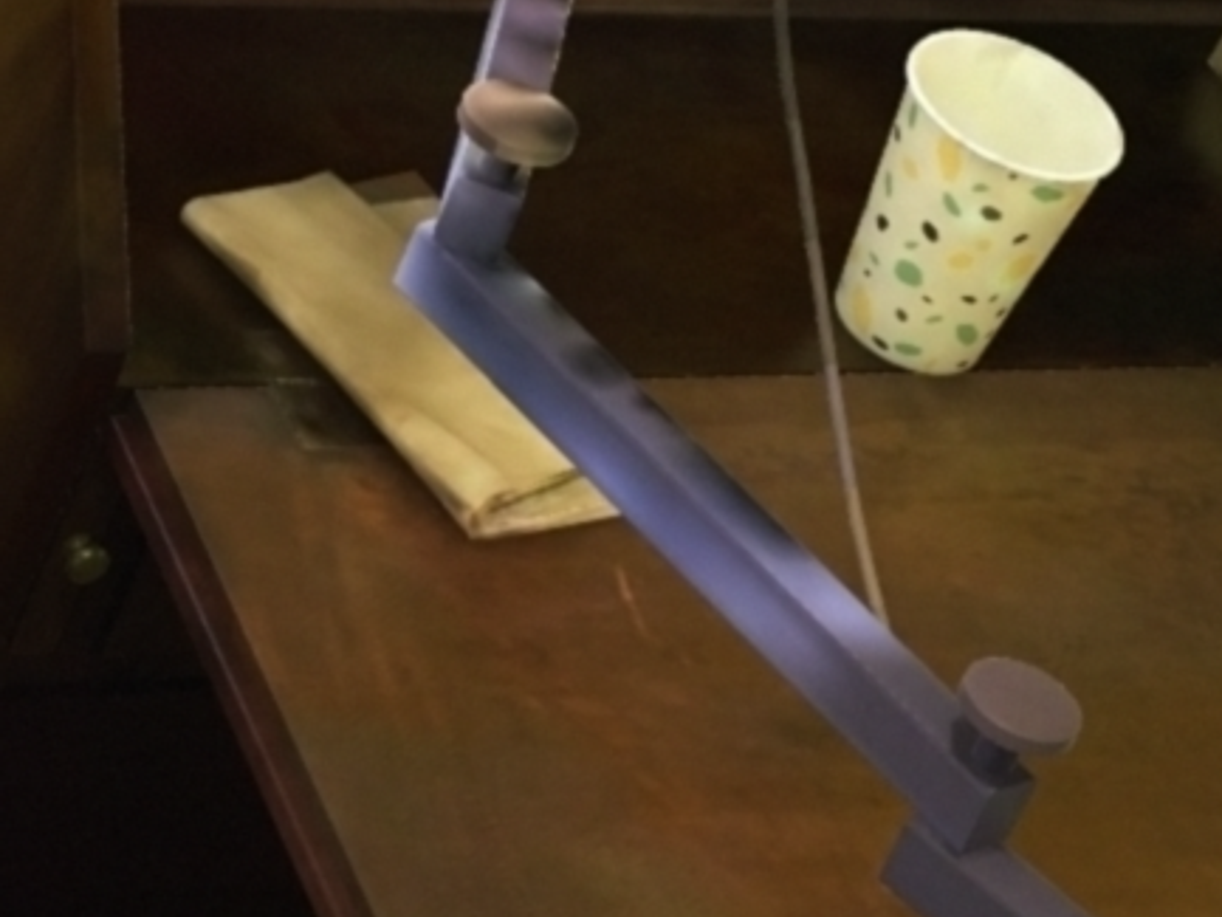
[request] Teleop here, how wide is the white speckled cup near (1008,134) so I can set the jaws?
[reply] 0.07 m.
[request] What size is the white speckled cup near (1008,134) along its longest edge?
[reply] 0.13 m.
